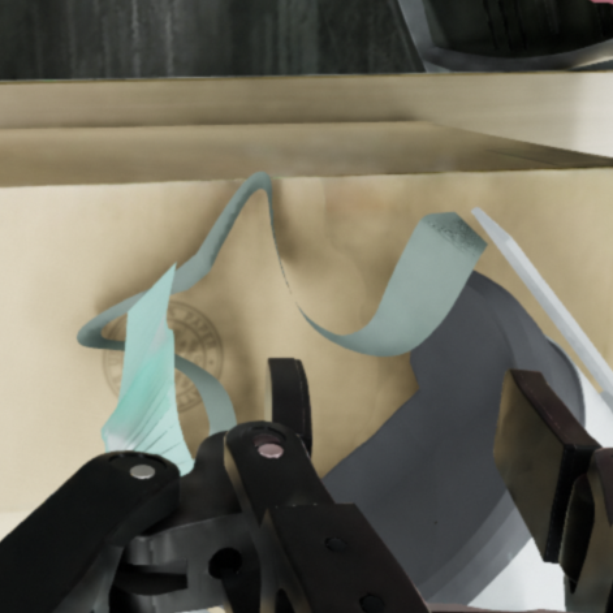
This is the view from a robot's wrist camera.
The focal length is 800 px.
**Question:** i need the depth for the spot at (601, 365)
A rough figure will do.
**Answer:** roughly 31 cm

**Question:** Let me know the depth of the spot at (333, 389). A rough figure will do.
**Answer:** roughly 37 cm

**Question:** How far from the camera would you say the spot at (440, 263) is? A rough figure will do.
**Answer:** roughly 30 cm

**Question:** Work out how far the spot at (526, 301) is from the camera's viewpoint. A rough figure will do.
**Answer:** roughly 38 cm

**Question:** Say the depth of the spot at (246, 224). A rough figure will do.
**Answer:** roughly 33 cm

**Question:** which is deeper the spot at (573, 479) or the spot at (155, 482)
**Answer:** the spot at (573, 479)

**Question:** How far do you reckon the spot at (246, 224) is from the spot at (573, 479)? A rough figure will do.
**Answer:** roughly 22 cm

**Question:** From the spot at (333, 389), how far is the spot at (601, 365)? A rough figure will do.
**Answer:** roughly 12 cm

